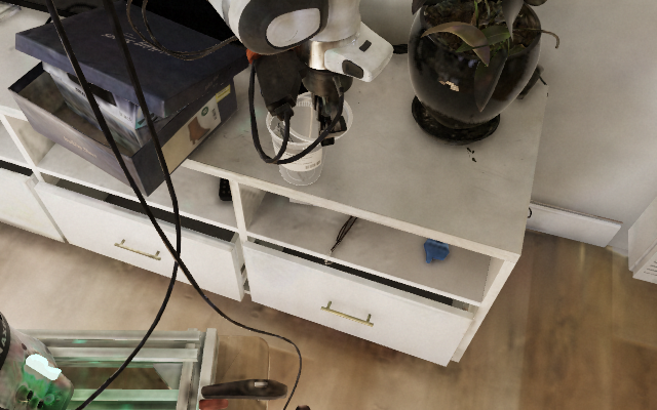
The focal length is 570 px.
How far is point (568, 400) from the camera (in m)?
1.46
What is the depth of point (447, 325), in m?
1.22
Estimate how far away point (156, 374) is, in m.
0.75
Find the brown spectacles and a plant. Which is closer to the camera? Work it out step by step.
Brown spectacles: pixel (327, 258), depth ≈ 117.7 cm
Plant: pixel (481, 36), depth ≈ 82.2 cm
Depths: 82.2 < 117.7
Closer to the camera: plant
